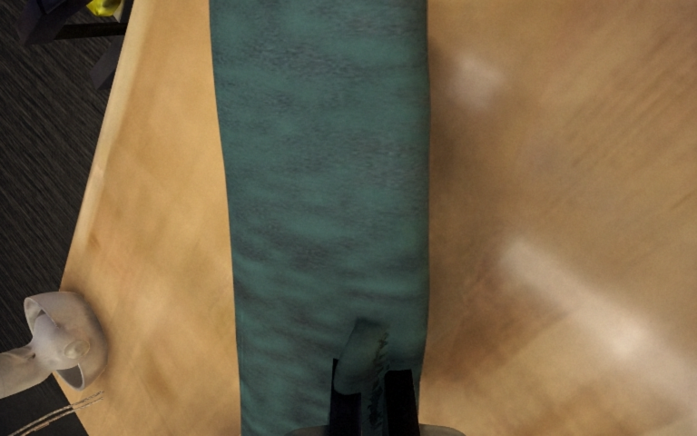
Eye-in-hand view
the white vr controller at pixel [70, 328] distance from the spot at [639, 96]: 49.9 centimetres
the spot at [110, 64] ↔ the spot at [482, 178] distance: 43.4 centimetres
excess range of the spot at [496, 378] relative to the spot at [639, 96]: 7.3 centimetres
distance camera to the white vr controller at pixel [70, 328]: 53.8 centimetres
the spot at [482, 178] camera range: 25.3 centimetres
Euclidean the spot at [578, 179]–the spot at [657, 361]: 7.4 centimetres
